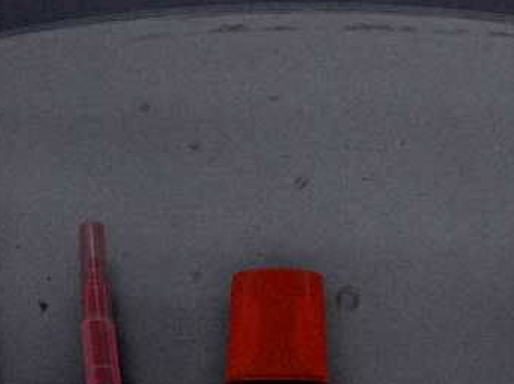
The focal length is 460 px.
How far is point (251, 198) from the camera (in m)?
0.160
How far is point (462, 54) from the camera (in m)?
0.211
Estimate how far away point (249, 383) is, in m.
0.106
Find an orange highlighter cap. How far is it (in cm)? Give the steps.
Position in the image: (297, 335)
Edge pixels: (228, 324), (326, 326)
Apparent size = sqrt((326 - 228)^2 + (326 - 324)^2) = 98 px
Physical size ≈ 2.6 cm
Depth = focal length * physical size / apparent size = 460 * 2.6 / 98 = 12.2 cm
